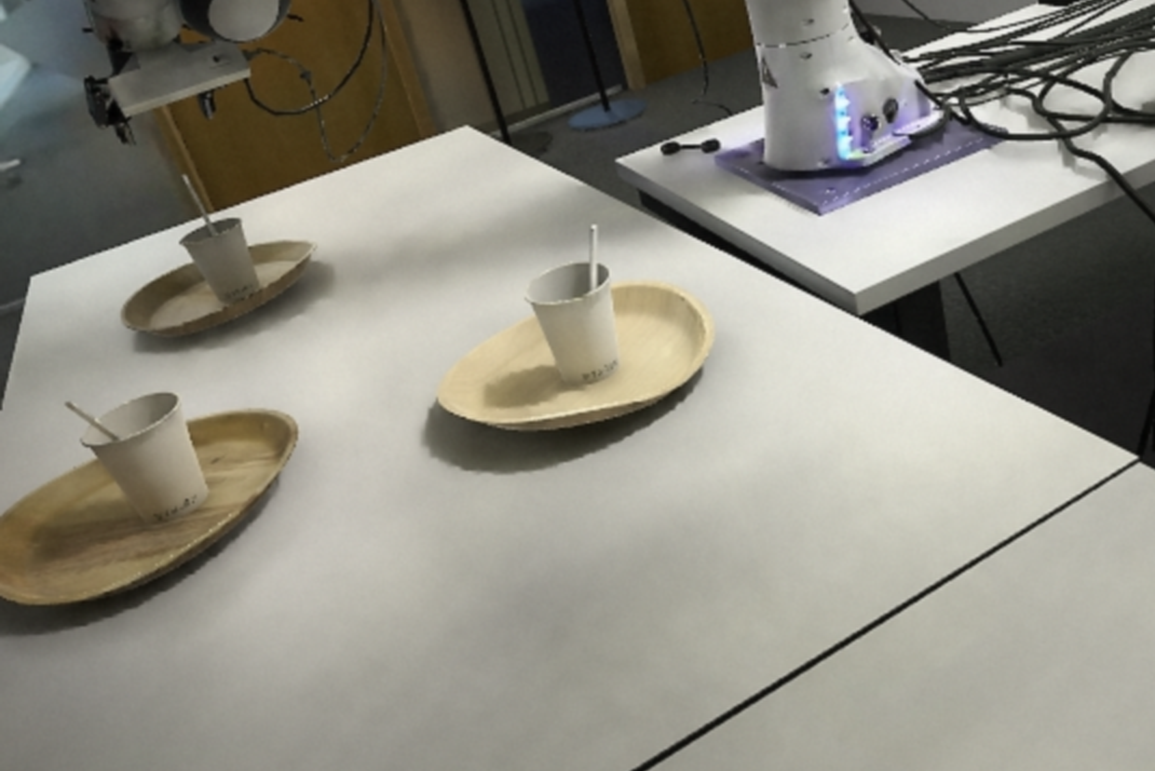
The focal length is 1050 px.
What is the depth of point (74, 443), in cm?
106.6
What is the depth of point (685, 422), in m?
0.841
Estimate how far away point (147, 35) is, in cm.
108.8
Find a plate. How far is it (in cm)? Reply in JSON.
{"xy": [275, 266], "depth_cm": 143.3}
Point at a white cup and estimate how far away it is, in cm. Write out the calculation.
Position in the image: (145, 480)
Edges: (120, 406), (199, 505)
Size in the image = √((199 − 120)² + (505 − 406)²) = 127 px
Physical size ≈ 10.8 cm
Depth = focal length × physical size ÷ size in the image = 1050 × 10.8 ÷ 127 = 89.3 cm
